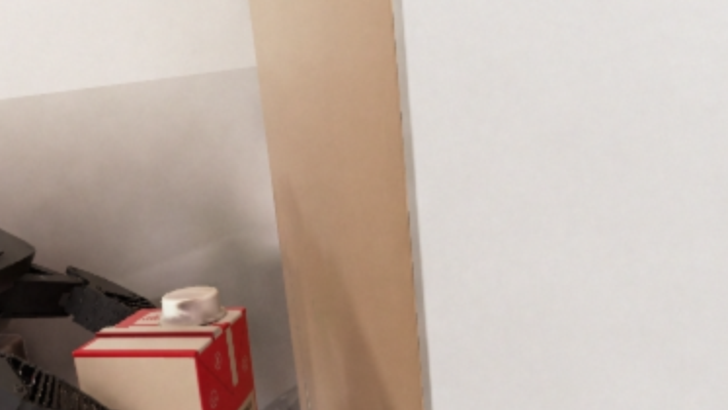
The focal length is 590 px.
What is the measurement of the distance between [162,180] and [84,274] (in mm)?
307

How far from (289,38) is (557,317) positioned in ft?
0.865

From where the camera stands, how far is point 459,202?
0.655ft

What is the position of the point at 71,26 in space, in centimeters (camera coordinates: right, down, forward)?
(-31.5, -19.1, 61.0)

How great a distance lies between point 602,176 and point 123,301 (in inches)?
10.81

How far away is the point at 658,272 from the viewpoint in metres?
0.212

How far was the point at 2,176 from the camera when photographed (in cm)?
60.6

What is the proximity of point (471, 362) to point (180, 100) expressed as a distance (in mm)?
530

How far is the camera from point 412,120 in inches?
7.65

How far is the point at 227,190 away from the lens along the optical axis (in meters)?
0.671

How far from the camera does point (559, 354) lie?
21.1 centimetres

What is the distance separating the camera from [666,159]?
20.7 cm

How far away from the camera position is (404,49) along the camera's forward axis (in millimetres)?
192

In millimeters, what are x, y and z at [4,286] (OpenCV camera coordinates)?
(-197, 44, 295)

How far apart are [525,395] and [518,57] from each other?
0.111 meters

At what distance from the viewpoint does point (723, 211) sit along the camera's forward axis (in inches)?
8.35

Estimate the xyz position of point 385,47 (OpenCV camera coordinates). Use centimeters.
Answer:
(0.5, -5.3, 21.5)
